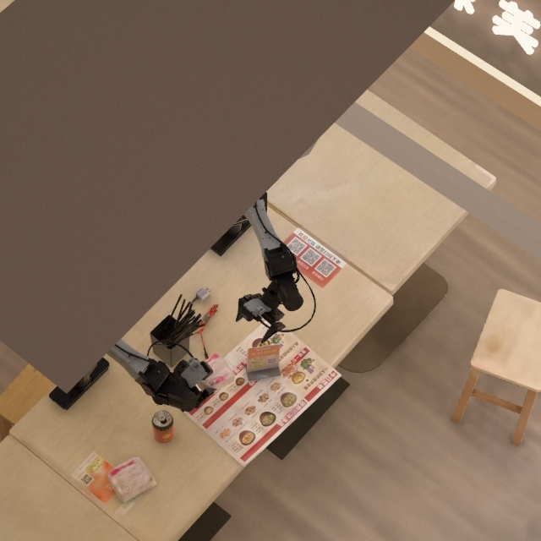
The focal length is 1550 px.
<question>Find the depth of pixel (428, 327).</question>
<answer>Measured from the camera, pixel (428, 327) is 5.6 metres away.</answer>
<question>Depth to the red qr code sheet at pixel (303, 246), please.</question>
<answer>Along the camera's viewing axis, the red qr code sheet at pixel (303, 246) is 4.9 metres out.</answer>
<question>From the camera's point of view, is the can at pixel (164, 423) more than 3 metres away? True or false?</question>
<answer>True.</answer>
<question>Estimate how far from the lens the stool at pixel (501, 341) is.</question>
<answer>In this image, the depth of the stool at pixel (501, 341) is roughly 5.1 metres.</answer>
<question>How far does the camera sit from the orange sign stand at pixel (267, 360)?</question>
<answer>From where the picture was taken, the orange sign stand at pixel (267, 360) is about 4.6 metres away.</answer>
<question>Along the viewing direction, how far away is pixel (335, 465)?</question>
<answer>Relative to the camera, pixel (335, 465) sits at a depth of 5.4 metres.</answer>
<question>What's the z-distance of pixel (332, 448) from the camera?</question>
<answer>In this image, the depth of pixel (332, 448) is roughly 5.4 metres.</answer>
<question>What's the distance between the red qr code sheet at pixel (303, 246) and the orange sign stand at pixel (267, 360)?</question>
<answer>From the red qr code sheet at pixel (303, 246) to the orange sign stand at pixel (267, 360) it is 0.5 metres.</answer>
